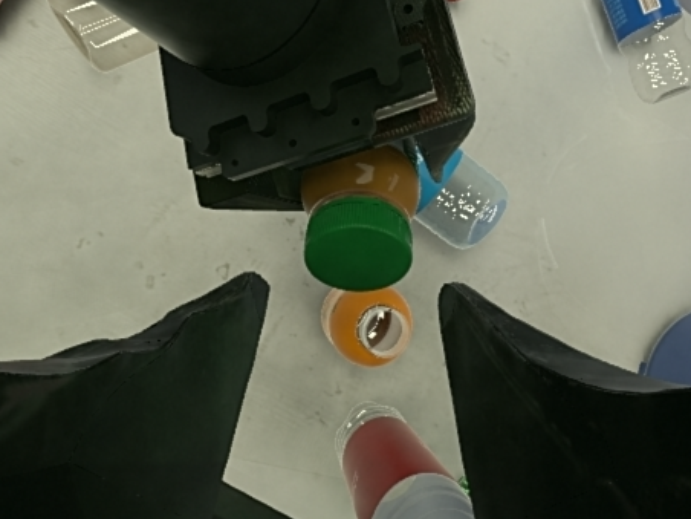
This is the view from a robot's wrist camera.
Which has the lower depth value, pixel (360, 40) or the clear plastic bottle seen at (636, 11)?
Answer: Pixel (360, 40).
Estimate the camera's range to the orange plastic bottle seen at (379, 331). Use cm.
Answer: 39.1 centimeters.
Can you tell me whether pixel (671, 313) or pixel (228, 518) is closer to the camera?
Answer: Pixel (228, 518).
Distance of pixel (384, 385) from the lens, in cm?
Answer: 39.3 centimeters.
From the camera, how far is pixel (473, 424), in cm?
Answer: 10.9 centimeters.
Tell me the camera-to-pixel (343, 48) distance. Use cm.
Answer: 10.9 centimeters.
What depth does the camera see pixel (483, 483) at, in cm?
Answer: 10.2 centimeters.
